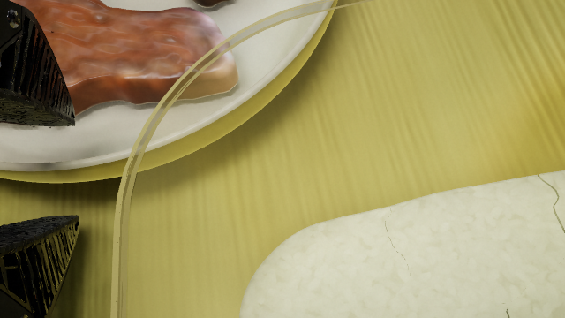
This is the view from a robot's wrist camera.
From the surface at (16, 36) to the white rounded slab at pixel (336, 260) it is 10.7 centimeters.
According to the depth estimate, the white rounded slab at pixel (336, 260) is 16.3 centimeters from the camera.
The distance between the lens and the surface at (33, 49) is 15.5 centimeters.
